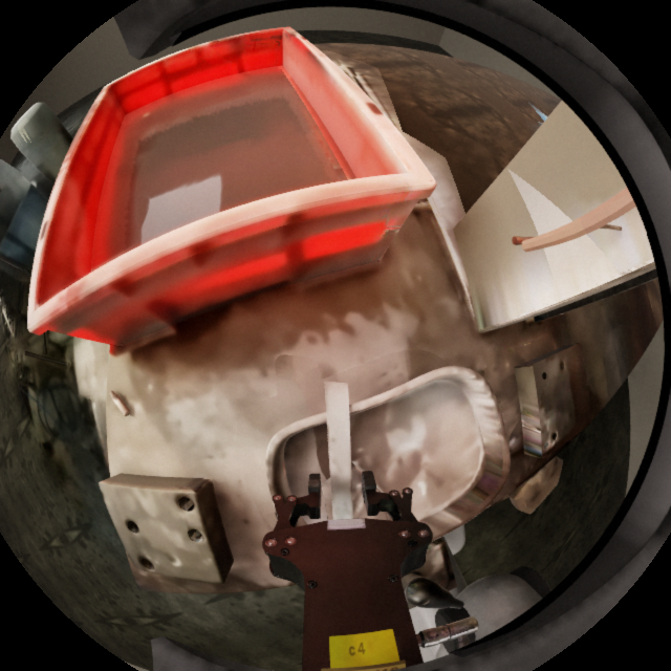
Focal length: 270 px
closest to cam between the metal plate at (x=543, y=429) and the black lever handle at (x=419, y=588)?
the black lever handle
In this picture, how far from the camera is the flat grey strip at (x=340, y=407) in m?
0.191 meters
I need the actual distance from the black lever handle at (x=419, y=588) to the flat grey strip at (x=340, y=407), not the on-screen one. (Unit: m)
0.211 meters
I want the one farther from the camera, the block at (x=153, y=509) or the spot at pixel (x=463, y=585).
the spot at pixel (x=463, y=585)
